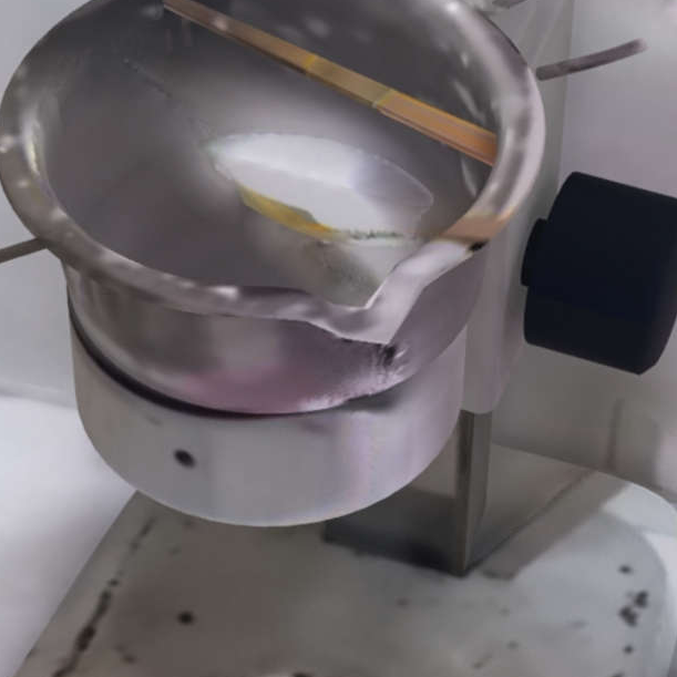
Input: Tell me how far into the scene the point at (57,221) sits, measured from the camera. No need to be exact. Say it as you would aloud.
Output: fifty-four centimetres
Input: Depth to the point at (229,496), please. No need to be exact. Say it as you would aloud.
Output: fifty-eight centimetres
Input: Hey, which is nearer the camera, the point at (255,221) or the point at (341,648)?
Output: the point at (255,221)
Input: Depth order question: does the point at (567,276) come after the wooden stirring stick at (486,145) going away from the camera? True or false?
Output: true
